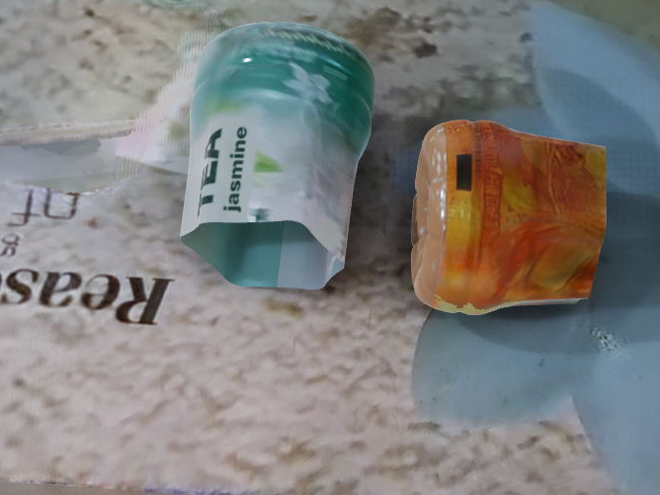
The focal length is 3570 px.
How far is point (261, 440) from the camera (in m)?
1.250
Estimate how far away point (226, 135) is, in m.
1.245
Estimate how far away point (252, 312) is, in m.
1.276
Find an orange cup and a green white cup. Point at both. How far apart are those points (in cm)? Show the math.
Orange cup: pixel (520, 194), depth: about 121.8 cm
Green white cup: pixel (274, 167), depth: about 123.6 cm
Difference in the image plane: about 8.4 cm
Depth difference = 123.6 - 121.8 = 1.8 cm
Straight-line distance = sqrt(difference in the image plane^2 + depth difference^2) = sqrt(8.4^2 + 1.8^2) = 8.6 cm
